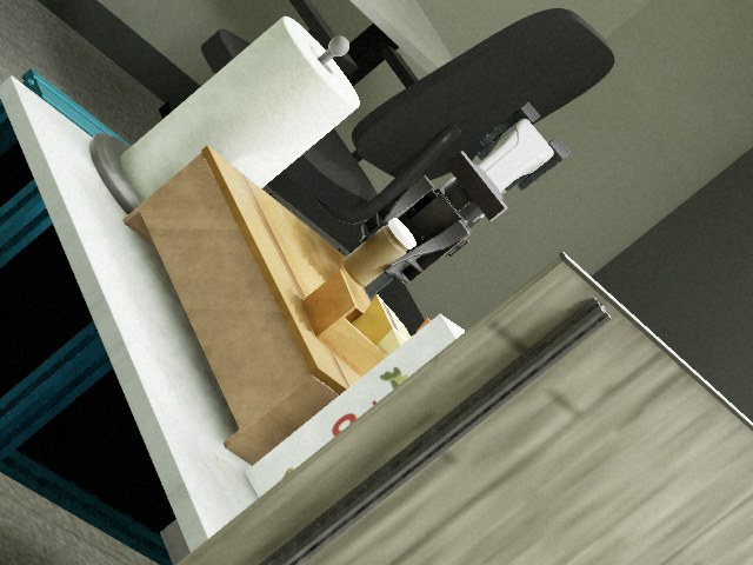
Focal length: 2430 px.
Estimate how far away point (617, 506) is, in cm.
260.0
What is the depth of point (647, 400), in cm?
249.6
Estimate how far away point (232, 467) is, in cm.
263.4
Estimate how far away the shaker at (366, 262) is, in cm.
295.6
